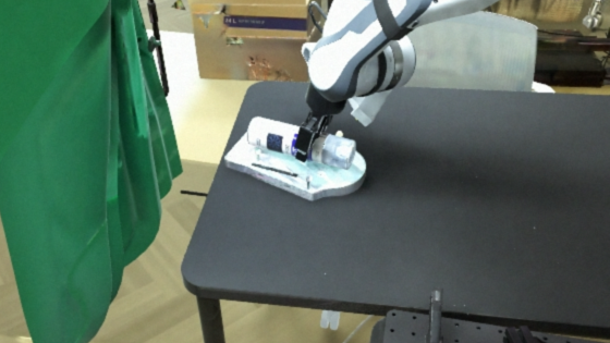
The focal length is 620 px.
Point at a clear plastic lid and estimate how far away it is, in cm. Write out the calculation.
Pixel: (343, 155)
Opposite edges: (334, 166), (342, 137)
Size in pixels = sqrt((342 - 334)**2 + (166 - 137)**2) = 30 px
Physical size ~ 5.8 cm
Depth = focal length * physical size / size in pixels = 620 * 5.8 / 30 = 119.9 cm
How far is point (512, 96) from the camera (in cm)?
143.0
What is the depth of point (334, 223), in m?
1.113
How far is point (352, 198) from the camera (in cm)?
116.7
